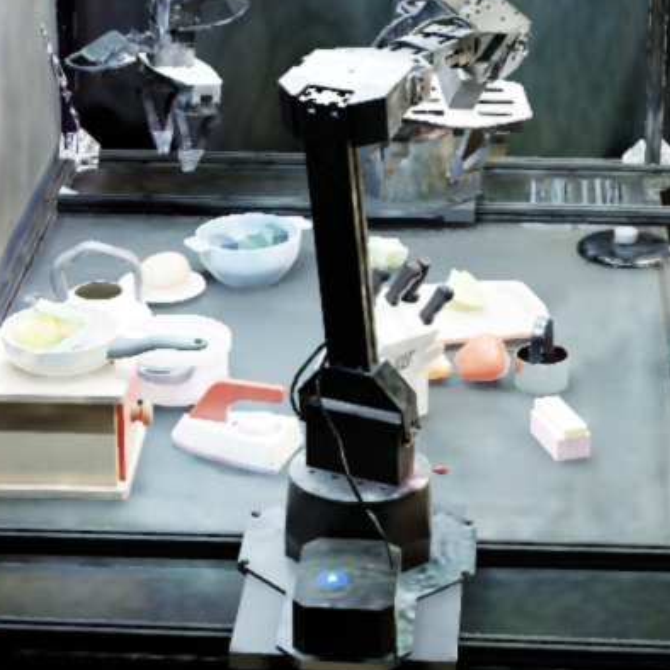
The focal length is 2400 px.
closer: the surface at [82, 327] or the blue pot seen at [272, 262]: surface at [82, 327]
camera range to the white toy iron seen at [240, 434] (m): 2.33
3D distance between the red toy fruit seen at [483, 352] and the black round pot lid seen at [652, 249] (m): 0.42
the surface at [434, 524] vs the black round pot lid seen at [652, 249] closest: surface at [434, 524]
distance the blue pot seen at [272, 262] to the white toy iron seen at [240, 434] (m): 0.42
